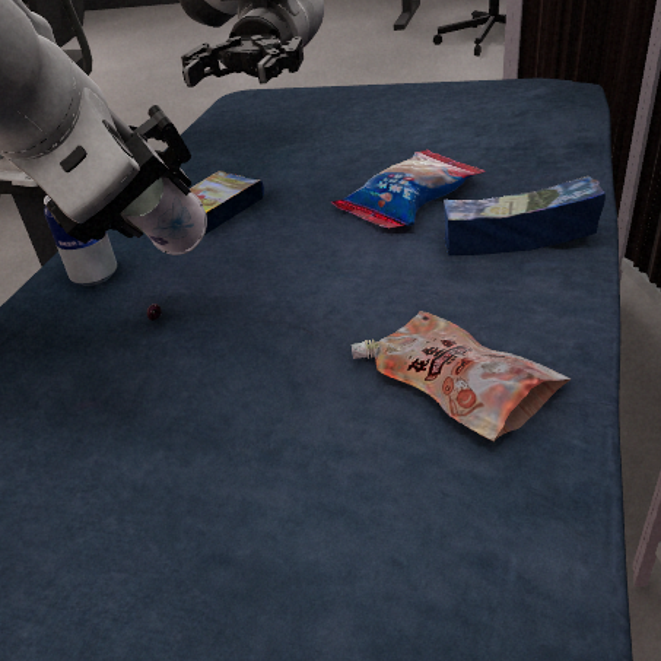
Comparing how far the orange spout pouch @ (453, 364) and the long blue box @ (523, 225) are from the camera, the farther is the long blue box.
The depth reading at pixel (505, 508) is 55 centimeters.
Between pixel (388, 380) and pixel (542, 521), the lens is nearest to pixel (542, 521).
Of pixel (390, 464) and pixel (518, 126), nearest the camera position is pixel (390, 464).
